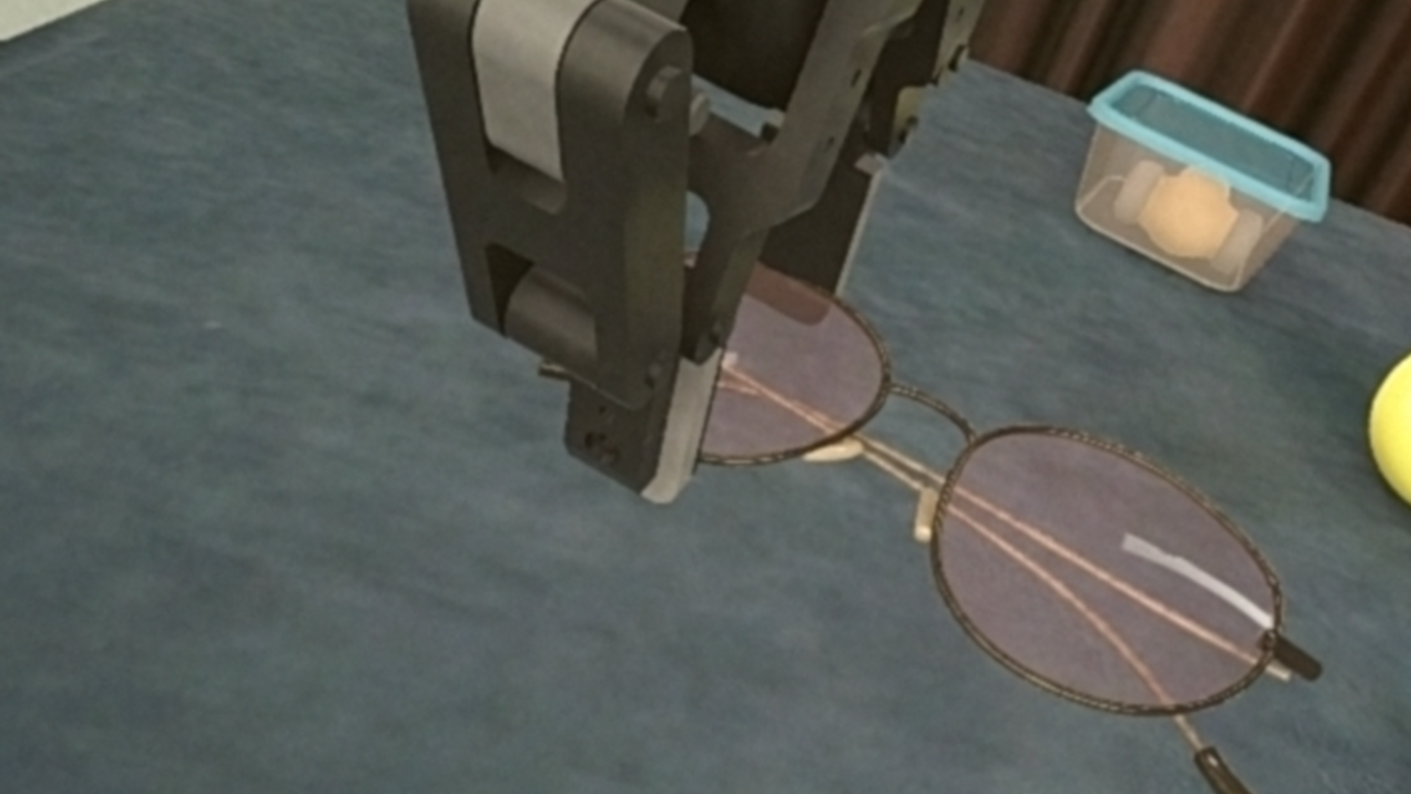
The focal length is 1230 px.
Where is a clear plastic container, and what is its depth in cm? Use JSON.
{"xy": [1180, 207], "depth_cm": 60.3}
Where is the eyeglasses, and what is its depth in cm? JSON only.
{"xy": [1128, 635], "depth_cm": 20.1}
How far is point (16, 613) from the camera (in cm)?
21.0
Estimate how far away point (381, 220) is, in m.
0.37
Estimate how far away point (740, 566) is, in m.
0.29
